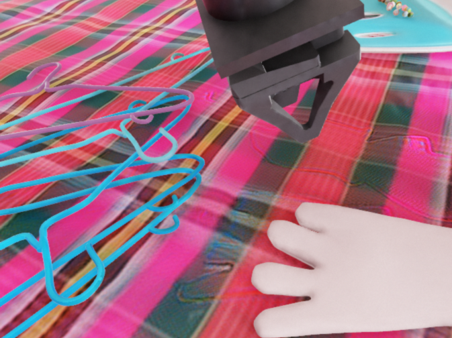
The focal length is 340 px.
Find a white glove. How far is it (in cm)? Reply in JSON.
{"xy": [374, 283], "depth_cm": 24.6}
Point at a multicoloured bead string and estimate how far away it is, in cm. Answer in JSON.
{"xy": [389, 1], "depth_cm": 61.5}
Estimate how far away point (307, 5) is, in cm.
14.6
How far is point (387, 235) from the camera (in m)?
0.273
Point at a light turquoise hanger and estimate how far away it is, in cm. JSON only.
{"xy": [131, 139], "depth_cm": 36.7}
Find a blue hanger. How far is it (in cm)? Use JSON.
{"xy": [49, 277], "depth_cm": 24.5}
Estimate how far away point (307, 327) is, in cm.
23.3
